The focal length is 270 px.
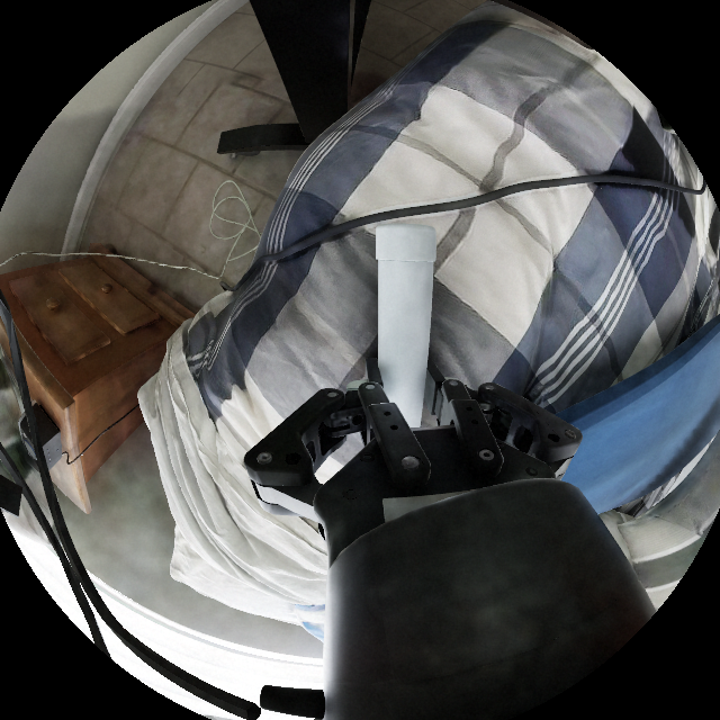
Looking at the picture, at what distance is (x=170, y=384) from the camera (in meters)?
0.244

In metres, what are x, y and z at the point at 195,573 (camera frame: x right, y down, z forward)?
(-0.307, 0.398, 0.320)

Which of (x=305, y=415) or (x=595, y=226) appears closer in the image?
(x=305, y=415)

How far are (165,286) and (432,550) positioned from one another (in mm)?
1046

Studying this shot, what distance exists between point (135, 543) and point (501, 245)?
968 mm

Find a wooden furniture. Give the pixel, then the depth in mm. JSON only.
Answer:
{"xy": [71, 341], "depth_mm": 342}

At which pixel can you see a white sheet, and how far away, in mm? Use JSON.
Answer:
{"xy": [236, 515], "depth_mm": 235}

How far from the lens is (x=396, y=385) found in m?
0.146

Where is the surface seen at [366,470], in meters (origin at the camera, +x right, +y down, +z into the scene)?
(0.002, 0.035, 0.080)

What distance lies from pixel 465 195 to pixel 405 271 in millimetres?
90

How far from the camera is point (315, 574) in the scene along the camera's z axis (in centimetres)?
25.1

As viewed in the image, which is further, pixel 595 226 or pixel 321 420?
pixel 595 226

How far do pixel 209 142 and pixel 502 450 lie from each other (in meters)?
1.052

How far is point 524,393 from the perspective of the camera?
0.201m

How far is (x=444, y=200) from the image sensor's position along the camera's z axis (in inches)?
6.00

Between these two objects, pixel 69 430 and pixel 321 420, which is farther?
pixel 69 430

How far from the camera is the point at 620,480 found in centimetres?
16.8

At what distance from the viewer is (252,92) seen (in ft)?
1.696

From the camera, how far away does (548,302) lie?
167mm
